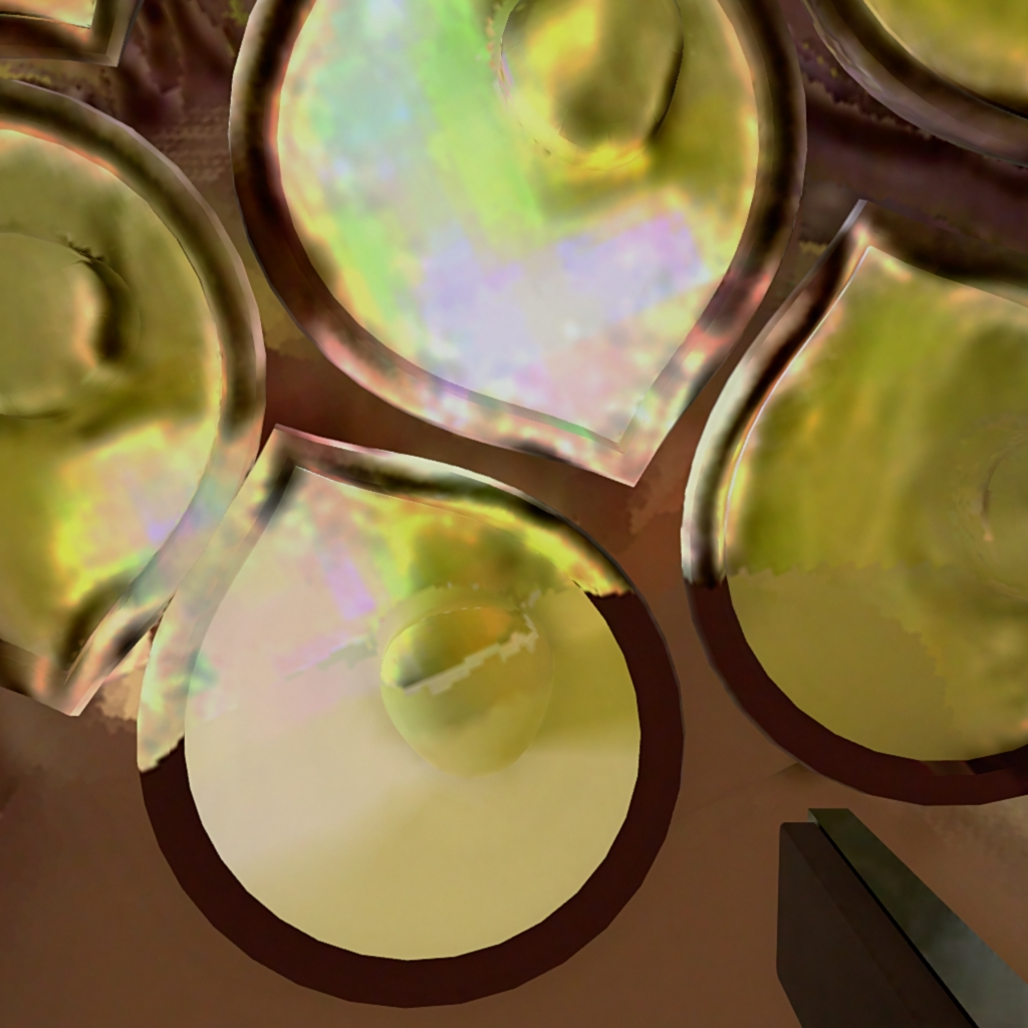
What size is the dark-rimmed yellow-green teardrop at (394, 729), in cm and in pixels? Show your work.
Real size ≈ 6.9 cm
Edges: (169, 604), (648, 870)
Size in pixels = √((648 − 169)² + (870 − 604)²) = 548 px
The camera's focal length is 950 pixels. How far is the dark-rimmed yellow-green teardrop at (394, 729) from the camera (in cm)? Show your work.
Distance from the camera = focal length × real size ÷ size in pixels = 950 × 6.9 ÷ 548 = 12.0 cm
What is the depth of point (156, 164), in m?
0.112
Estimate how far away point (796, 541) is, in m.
0.121
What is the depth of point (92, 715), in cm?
14.6
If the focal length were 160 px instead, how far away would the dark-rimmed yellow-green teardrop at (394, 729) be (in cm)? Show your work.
Distance from the camera = focal length × real size ÷ size in pixels = 160 × 6.9 ÷ 548 = 2.0 cm
